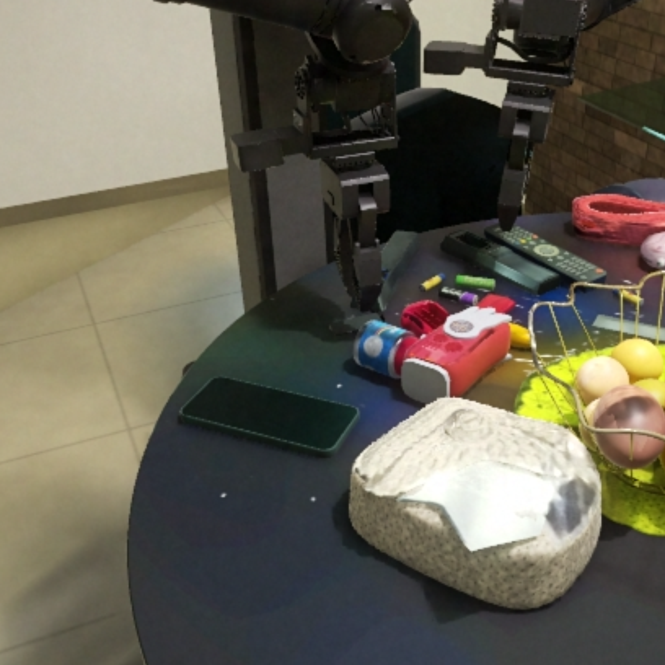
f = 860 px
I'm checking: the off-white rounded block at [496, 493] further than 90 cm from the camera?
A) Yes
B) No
B)
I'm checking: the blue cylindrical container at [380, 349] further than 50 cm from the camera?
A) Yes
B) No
A)
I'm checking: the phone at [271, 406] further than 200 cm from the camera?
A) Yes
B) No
B)
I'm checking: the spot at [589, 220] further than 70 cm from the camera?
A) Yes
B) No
A)
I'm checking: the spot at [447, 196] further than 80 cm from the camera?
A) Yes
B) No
A)
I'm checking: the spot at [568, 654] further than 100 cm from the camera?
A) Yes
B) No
B)
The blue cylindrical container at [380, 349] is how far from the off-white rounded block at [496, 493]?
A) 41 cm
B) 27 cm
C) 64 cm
B)
